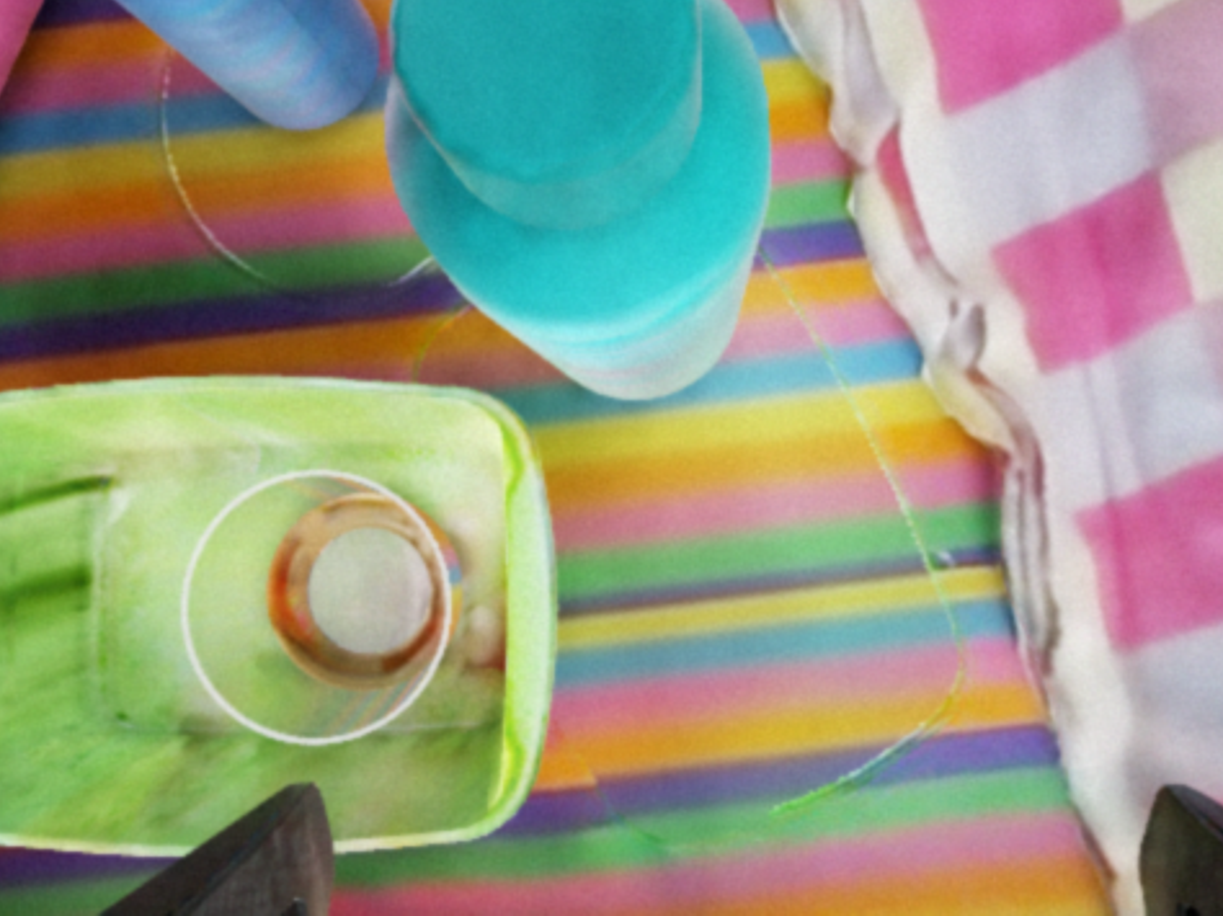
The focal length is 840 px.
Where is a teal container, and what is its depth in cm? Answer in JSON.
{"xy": [643, 285], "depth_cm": 19.6}
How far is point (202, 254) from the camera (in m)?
0.406
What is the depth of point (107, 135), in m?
0.409
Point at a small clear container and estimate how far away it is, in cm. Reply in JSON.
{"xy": [328, 563], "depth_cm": 39.3}
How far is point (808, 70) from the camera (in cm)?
40.4
